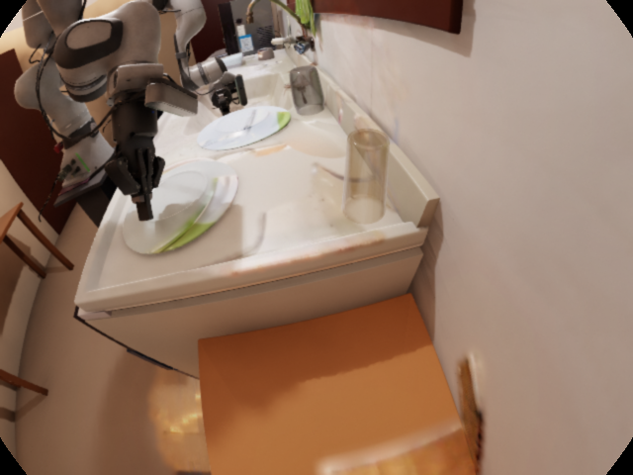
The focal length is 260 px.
Question: In terms of depth, which comes first from the camera: the transparent grey container @ column 307, row 92 or the spot at pixel column 234, row 468?
Answer: spot at pixel column 234, row 468

Question: Please report the distance between the lens and the drinking glass @ column 364, row 155. Measure in metres. Just the number.
Answer: 0.276

Question: From this vantage point, how far off is the spot at pixel column 398, row 201 (metres)? Just the number.
Answer: 0.356

Question: Next: the spot at pixel column 497, row 433 or the spot at pixel column 258, row 371, which is closer to the camera?
Answer: spot at pixel column 497, row 433

Question: Does the spot at pixel column 326, row 265 lie farther from the camera than the spot at pixel column 547, row 213? Answer yes or no.
Answer: Yes

Question: What's the distance from my viewpoint to the spot at pixel column 178, row 232 (metres)? Just the number.
Answer: 0.363

